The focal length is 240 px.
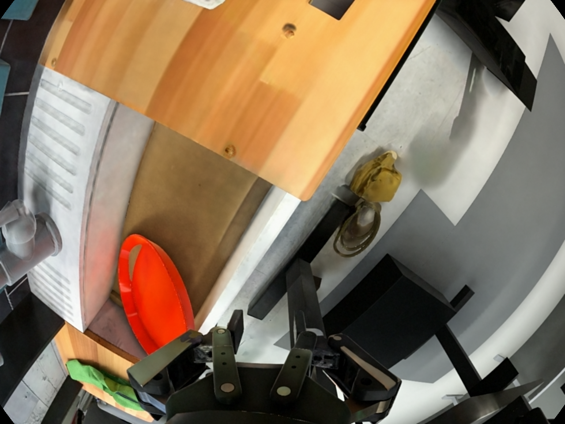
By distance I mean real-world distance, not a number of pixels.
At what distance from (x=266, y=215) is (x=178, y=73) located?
127 millimetres

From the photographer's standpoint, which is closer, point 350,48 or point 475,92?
point 350,48

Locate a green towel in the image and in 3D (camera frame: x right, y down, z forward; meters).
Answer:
(129, 399), at (-0.261, 0.320, 0.250)

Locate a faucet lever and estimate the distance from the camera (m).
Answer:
(15, 216), 0.099 m

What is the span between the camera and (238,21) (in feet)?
0.367

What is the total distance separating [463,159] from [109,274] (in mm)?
1094

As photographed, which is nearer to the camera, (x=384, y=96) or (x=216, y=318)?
(x=216, y=318)

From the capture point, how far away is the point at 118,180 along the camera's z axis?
0.202 meters

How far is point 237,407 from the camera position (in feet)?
0.245

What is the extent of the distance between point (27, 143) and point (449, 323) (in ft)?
5.693

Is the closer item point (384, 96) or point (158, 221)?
point (158, 221)

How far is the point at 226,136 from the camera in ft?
0.462

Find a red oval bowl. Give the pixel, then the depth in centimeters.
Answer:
[152, 312], 27.4 centimeters

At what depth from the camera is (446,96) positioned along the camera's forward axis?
24.56 inches

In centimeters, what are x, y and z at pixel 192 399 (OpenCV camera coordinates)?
(-4.0, 8.4, 7.6)

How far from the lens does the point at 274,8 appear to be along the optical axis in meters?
0.109

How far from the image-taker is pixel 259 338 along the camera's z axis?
1.025 metres

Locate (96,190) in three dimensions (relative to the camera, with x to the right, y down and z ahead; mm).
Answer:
(-169, -20, 168)

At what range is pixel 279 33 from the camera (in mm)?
116

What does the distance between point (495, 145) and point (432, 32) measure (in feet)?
1.746
